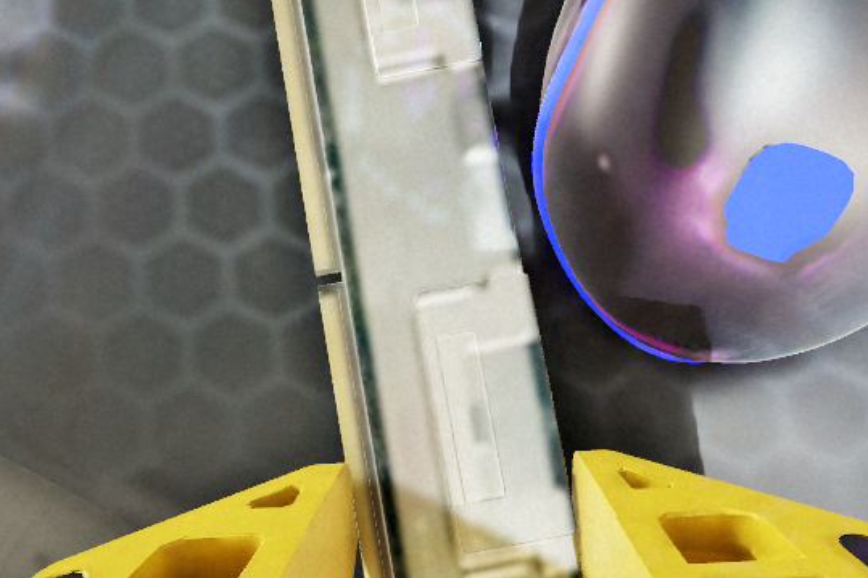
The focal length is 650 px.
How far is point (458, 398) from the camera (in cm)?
9.3
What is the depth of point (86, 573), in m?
0.06
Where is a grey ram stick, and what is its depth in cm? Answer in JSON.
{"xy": [427, 156], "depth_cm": 9.6}
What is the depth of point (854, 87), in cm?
7.2
